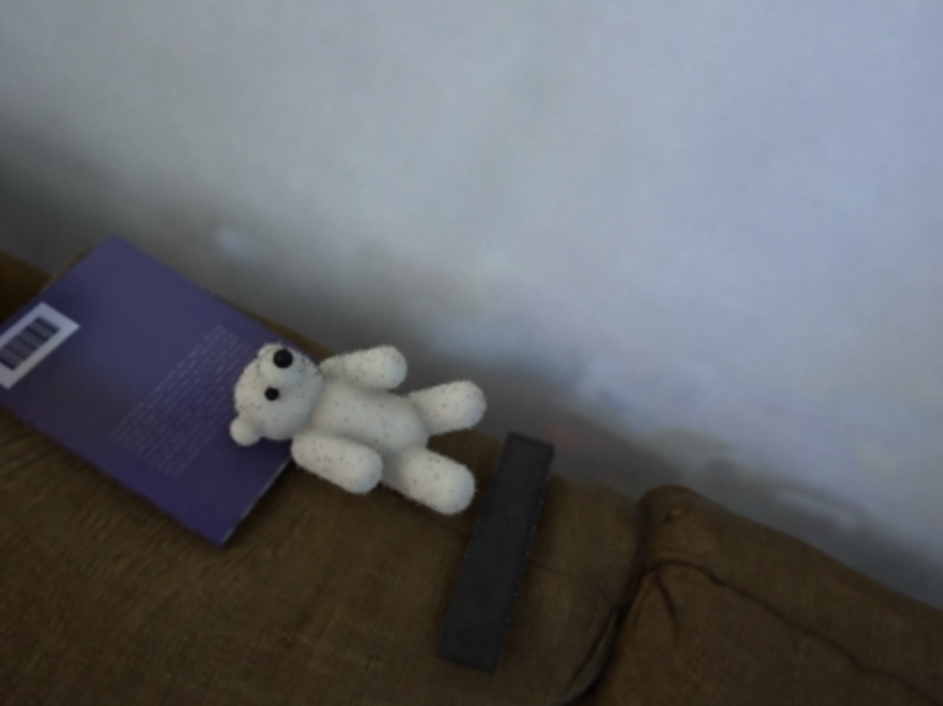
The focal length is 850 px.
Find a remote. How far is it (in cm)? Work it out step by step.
Pixel: (525, 481)
Edges: (463, 664), (536, 439)
Apparent size = sqrt((536 - 463)**2 + (664 - 439)**2) = 237 px
Actual size ~ 17.6 cm
Depth = focal length * actual size / apparent size = 850 * 17.6 / 237 = 63.1 cm
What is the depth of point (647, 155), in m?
0.65
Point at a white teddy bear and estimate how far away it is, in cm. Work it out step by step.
Pixel: (293, 403)
Edges: (343, 487), (377, 345)
Apparent size = sqrt((377 - 343)**2 + (487 - 345)**2) = 146 px
Actual size ~ 10.4 cm
Depth = focal length * actual size / apparent size = 850 * 10.4 / 146 = 60.5 cm
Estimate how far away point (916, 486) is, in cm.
79.0
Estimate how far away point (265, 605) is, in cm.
57.8
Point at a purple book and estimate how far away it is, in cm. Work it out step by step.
Pixel: (97, 382)
Edges: (32, 301), (284, 465)
Apparent size = sqrt((284 - 32)**2 + (465 - 301)**2) = 301 px
Actual size ~ 22.9 cm
Depth = focal length * actual size / apparent size = 850 * 22.9 / 301 = 64.7 cm
